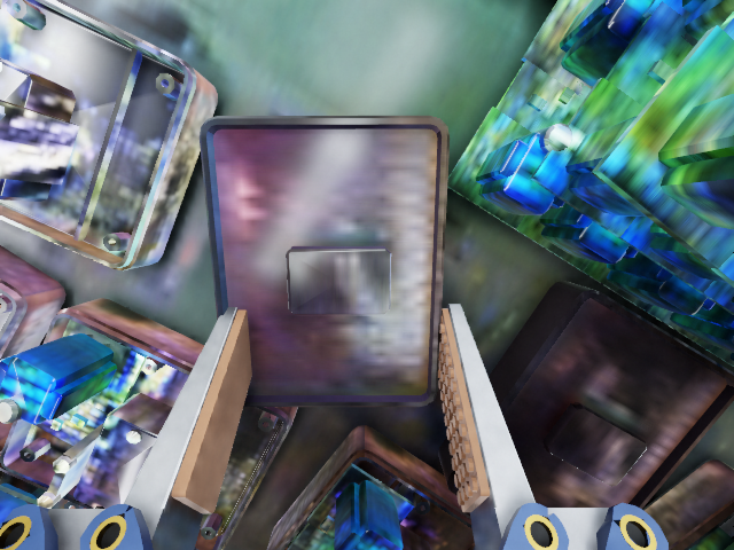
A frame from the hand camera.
What distance is the dark shell located at [310, 250] from the camera at in cm? No need to be exact.

10 centimetres

What distance is the point at [174, 547] from the camera at in cm? No need to be exact.

7 centimetres

What distance is the point at [656, 358] from the camera at in cm? No need to be exact.

12 centimetres

What distance is the point at [241, 460] from the camera at in cm? No need to be exact.

13 centimetres

What distance is the point at [662, 458] from the camera at in cm? No need to be exact.

13 centimetres

